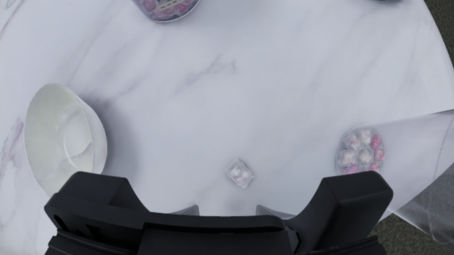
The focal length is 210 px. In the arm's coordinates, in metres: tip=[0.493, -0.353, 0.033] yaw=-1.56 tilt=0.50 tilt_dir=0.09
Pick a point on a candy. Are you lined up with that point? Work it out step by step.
Candy: pixel (237, 166)
Going straight down, the gripper lands at: (229, 193)
Gap right in the picture ~ 0.007 m
Gap up in the picture ~ 0.028 m
Picture right, in the arm's axes = (cos(yaw), sin(yaw)) = (cos(-1.56), sin(-1.56)) = (0.011, -1.000)
Picture up, in the arm's axes = (-sin(yaw), cos(yaw)) = (1.000, 0.011)
Move = gap right * picture right + gap up * picture up = 0.007 * (0.011, -1.000) + 0.028 * (1.000, 0.011) = (0.028, -0.007) m
New position = tip + move = (0.493, -0.353) + (0.028, -0.007) = (0.521, -0.360) m
Distance to move = sqrt(0.028**2 + (-0.007)**2) = 0.029 m
Lined up (within 0.02 m)? 0.029 >= 0.02, so no
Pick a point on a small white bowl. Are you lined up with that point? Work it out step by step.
Small white bowl: pixel (64, 117)
Going straight down, the gripper lands at: (229, 193)
Gap right in the picture ~ -0.197 m
Gap up in the picture ~ 0.071 m
Picture right, in the arm's axes = (cos(yaw), sin(yaw)) = (cos(-1.56), sin(-1.56)) = (0.011, -1.000)
Picture up, in the arm's axes = (-sin(yaw), cos(yaw)) = (1.000, 0.011)
Move = gap right * picture right + gap up * picture up = -0.197 * (0.011, -1.000) + 0.071 * (1.000, 0.011) = (0.069, 0.198) m
New position = tip + move = (0.493, -0.353) + (0.069, 0.198) = (0.562, -0.155) m
Distance to move = sqrt(0.069**2 + 0.198**2) = 0.210 m
Lined up (within 0.02 m)? 0.210 >= 0.02, so no
